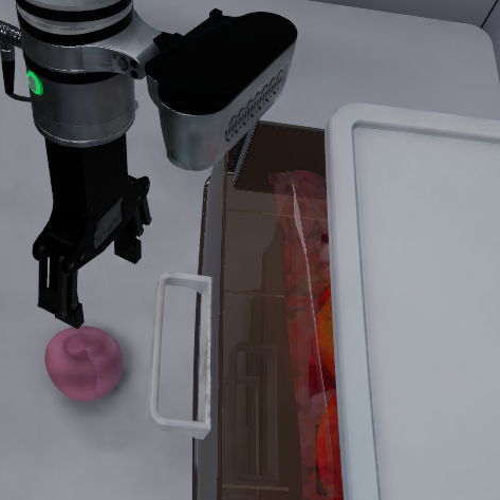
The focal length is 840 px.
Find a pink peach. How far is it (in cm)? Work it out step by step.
Position in the image: (78, 353)
Edge pixels: (50, 379), (119, 344)
Apparent span = √((119 - 50)² + (379 - 344)²) = 77 px
Actual span ≈ 6.3 cm
Depth = focal length × actual span / apparent span = 840 × 6.3 / 77 = 68.7 cm
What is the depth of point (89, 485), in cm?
69.4
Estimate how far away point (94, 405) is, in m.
0.73
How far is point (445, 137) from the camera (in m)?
0.57
